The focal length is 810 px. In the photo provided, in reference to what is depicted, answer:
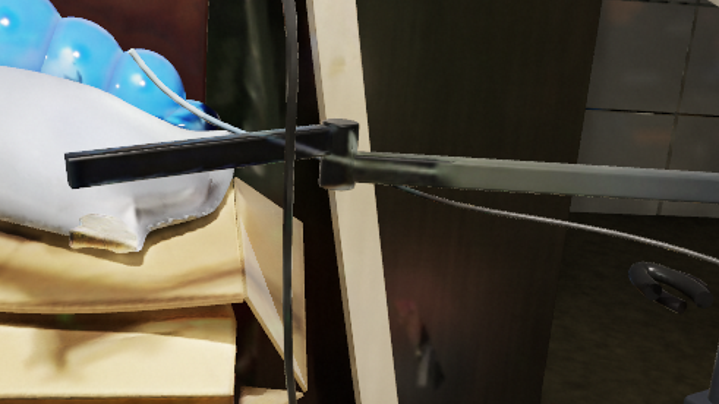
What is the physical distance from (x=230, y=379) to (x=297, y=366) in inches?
3.33

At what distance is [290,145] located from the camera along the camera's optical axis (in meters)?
0.360

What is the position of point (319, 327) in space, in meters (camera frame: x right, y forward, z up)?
(-0.096, 1.982, -0.304)

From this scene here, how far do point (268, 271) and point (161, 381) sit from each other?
0.195 m

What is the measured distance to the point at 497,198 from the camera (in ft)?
6.307

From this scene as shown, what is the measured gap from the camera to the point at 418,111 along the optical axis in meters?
1.838

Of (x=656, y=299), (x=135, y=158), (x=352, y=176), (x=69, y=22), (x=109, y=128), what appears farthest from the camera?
(x=69, y=22)

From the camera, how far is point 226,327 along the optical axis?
31.26 inches

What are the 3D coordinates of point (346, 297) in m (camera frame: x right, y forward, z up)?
(-0.021, 1.297, -0.153)

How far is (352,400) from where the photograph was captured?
6.738ft

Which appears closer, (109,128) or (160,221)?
(160,221)

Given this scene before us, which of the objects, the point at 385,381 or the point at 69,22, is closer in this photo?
the point at 69,22

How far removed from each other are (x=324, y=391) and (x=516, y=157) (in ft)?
2.455

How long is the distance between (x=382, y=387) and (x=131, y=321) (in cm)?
62.8

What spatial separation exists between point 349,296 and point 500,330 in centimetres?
86.0

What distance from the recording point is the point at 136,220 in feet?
2.605

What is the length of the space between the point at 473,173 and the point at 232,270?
264 mm

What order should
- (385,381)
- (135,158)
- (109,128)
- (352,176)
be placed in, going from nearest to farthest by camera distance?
(135,158) → (352,176) → (109,128) → (385,381)

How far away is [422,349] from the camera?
2028 mm

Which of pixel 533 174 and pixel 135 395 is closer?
pixel 533 174

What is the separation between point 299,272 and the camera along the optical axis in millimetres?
1001

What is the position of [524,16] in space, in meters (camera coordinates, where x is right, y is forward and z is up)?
(0.369, 1.794, 0.413)

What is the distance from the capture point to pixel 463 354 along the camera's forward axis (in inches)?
80.50
